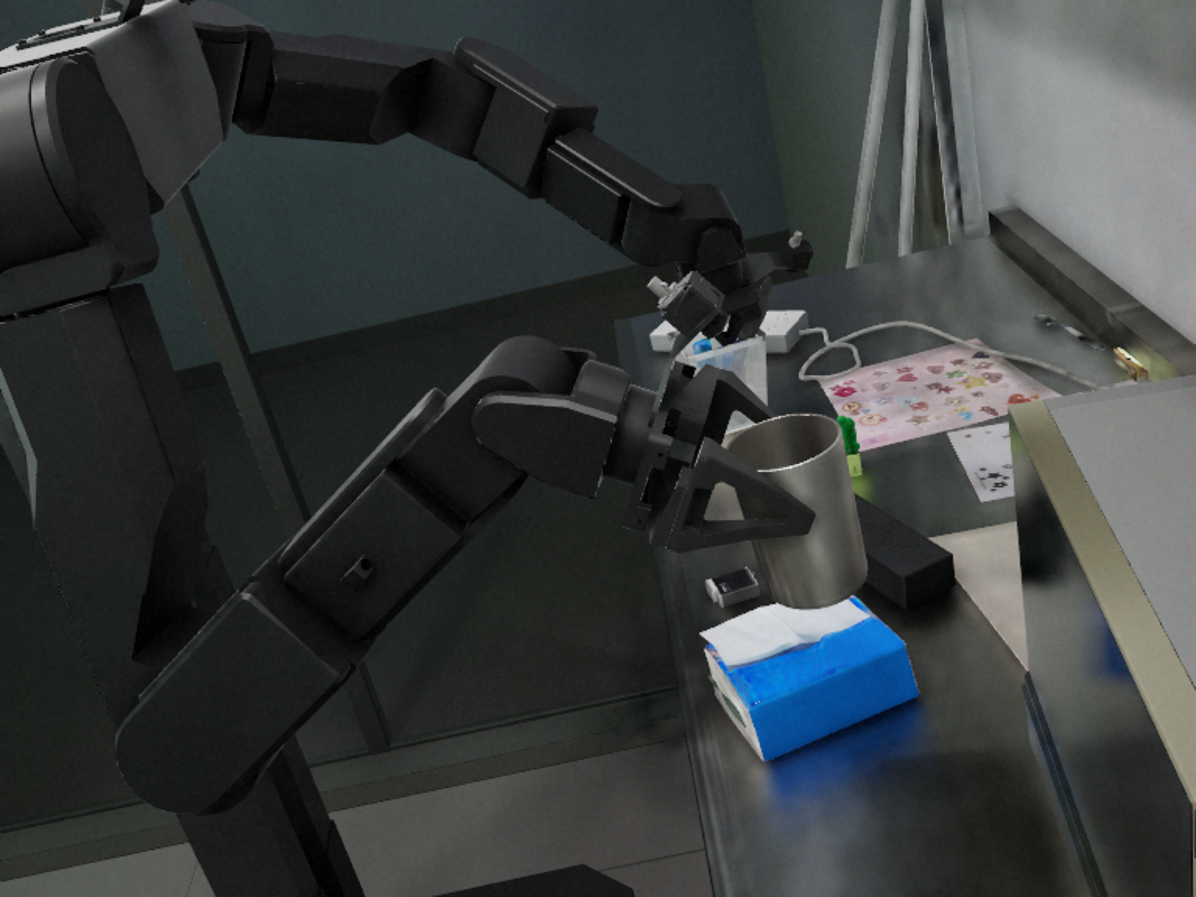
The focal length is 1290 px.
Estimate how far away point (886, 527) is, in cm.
118.2
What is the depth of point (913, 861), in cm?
87.0
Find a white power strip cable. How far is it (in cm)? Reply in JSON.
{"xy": [818, 377], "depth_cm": 156.1}
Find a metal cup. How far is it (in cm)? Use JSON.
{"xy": [798, 578], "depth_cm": 74.3}
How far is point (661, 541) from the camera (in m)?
0.721
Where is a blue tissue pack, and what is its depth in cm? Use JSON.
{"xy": [757, 670], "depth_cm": 100.4}
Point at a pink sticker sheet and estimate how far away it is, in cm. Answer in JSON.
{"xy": [893, 413], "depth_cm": 144.6}
